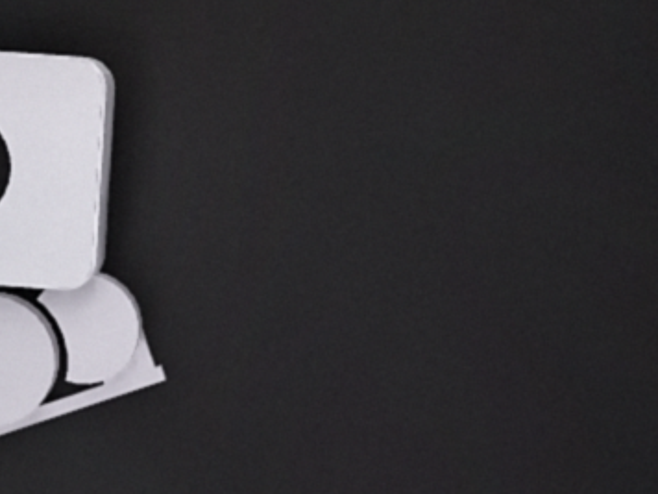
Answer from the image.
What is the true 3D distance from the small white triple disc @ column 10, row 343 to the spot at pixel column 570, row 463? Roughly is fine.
5 cm
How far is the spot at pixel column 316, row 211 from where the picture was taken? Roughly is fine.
17 cm
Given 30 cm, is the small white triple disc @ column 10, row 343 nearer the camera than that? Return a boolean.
true
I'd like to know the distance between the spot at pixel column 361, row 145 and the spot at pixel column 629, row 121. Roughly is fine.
2 cm
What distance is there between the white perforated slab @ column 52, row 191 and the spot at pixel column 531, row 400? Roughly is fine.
4 cm
